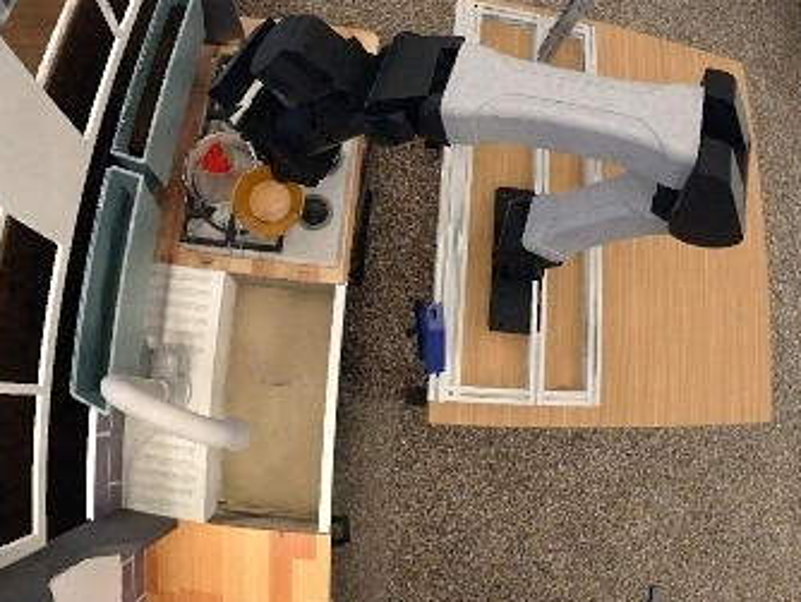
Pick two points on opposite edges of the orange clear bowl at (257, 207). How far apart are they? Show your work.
Actual size ≈ 6.2 cm
Edges: (249, 231), (278, 184)
Size in the image = √((278 - 249)² + (231 - 184)²) = 55 px
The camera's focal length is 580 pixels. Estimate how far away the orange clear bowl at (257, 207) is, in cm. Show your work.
Distance = focal length · actual size / size in the image = 580 · 6.2 / 55 = 65.4 cm
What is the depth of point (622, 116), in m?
0.380
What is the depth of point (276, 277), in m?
0.712
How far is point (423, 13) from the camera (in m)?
1.467
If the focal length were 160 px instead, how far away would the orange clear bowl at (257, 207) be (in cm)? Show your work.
Distance = focal length · actual size / size in the image = 160 · 6.2 / 55 = 18.0 cm
